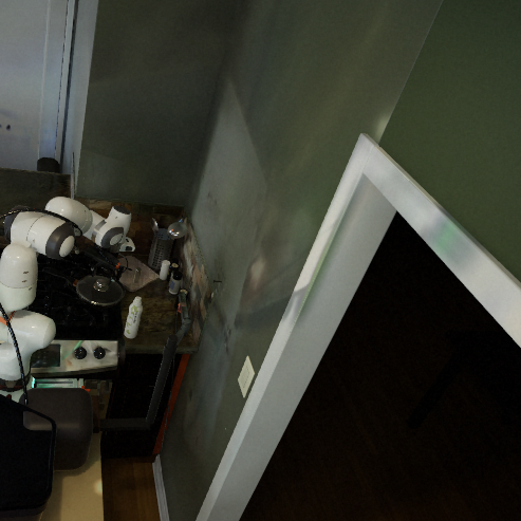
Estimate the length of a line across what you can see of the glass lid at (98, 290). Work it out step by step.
True span ≈ 18.8 cm
Edges: (77, 290), (122, 290)
Span in pixels = 122 - 77 = 45 px
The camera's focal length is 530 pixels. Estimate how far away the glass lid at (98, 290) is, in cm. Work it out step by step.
Depth = focal length × true span / span in pixels = 530 × 18.8 / 45 = 221.4 cm
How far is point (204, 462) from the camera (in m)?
2.070
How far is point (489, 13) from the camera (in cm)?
87.8
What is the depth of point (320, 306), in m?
1.403
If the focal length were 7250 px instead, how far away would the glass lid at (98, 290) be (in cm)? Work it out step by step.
Depth = focal length × true span / span in pixels = 7250 × 18.8 / 45 = 3028.9 cm
